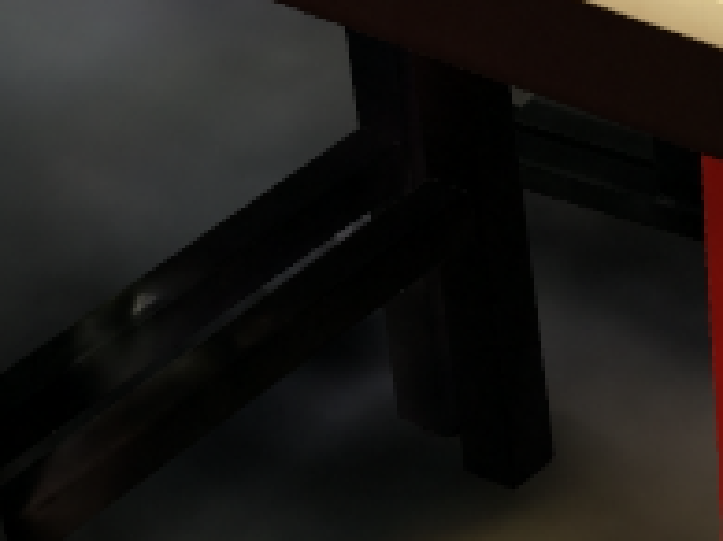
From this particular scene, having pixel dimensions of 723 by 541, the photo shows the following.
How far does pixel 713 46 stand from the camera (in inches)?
141.53

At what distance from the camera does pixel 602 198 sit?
500.1cm

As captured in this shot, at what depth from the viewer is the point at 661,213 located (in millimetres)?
4970

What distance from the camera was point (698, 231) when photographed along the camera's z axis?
16.258ft

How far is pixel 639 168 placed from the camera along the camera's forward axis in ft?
16.43

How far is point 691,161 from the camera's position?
16.196ft

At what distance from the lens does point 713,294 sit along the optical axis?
4.43m
